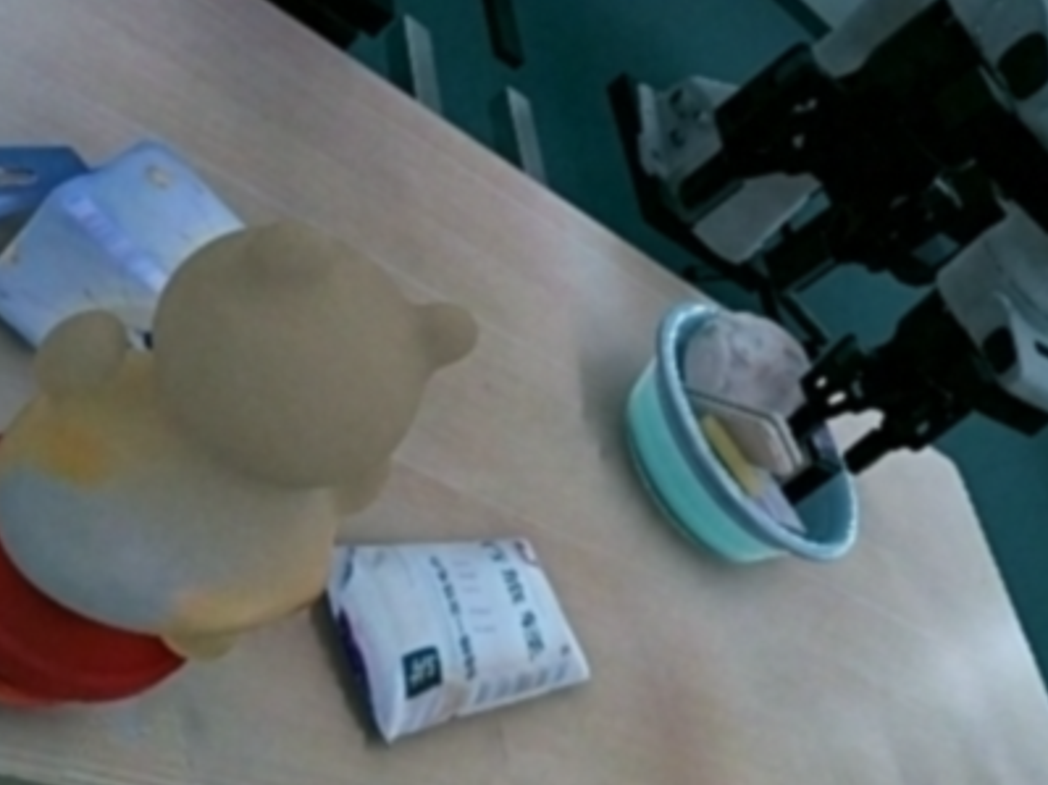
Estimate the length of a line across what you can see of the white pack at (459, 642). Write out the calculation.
Actual size ≈ 9.6 cm
Edges: (423, 543), (484, 708)
Apparent size = √((484 - 423)² + (708 - 543)²) = 176 px
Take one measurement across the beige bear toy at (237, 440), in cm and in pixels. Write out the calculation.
Actual size ≈ 12.9 cm
Edges: (55, 328), (356, 514)
Apparent size = √((356 - 55)² + (514 - 328)²) = 354 px
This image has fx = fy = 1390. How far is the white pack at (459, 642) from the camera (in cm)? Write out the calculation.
Depth = focal length · actual size / apparent size = 1390 · 9.6 / 176 = 75.8 cm
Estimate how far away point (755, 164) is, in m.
0.682
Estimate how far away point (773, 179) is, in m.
1.328
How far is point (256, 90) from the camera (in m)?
0.934
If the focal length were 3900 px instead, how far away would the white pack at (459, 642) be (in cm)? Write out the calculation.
Depth = focal length · actual size / apparent size = 3900 · 9.6 / 176 = 212.7 cm
